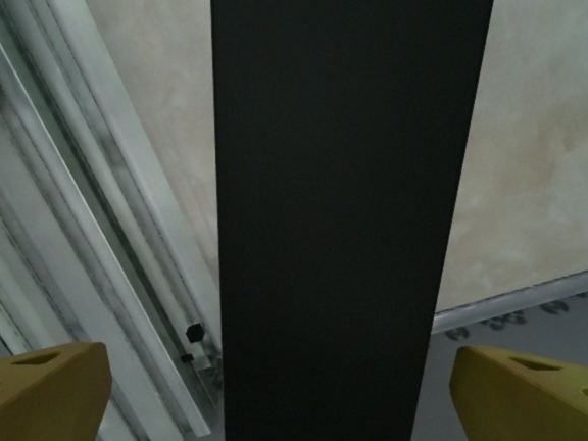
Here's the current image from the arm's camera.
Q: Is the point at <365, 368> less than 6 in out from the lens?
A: Yes
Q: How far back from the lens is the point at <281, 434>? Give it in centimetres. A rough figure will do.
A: It's about 8 cm away.
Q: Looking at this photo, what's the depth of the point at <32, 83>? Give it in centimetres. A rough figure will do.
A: 16 cm or so.
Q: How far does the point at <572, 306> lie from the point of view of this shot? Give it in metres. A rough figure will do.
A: Somewhere near 0.24 m.
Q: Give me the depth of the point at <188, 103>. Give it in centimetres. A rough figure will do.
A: I'd say 16 cm.
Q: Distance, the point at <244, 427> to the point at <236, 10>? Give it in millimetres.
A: It comes to 79 mm.
